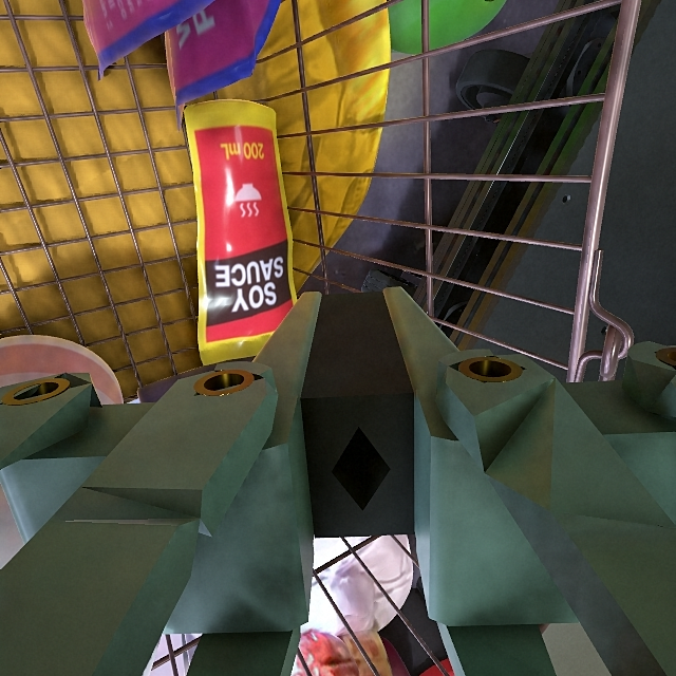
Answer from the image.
Q1. how far left-right is the wire basket at (609, 120) relative to the hand
[inches]
A1. right by 3.0

Q2. My fingers need to get to the surface at (116, 54). Left or right, up or down, forward or back, by how much each? [inches]
A2. left by 3.7; up by 3.2; forward by 4.3

Q3. gap between jaw tips and the surface at (157, 139)? [inches] Digits only.
A3. 8.4

Q4. What advance is still needed to bring the fingertips level with the wire basket at (609, 120)? [inches] Digits only.
A4. 2.1

Q5. How far is the surface at (167, 101) laterally from where the fingertips are? [inches]
A5. left by 4.0

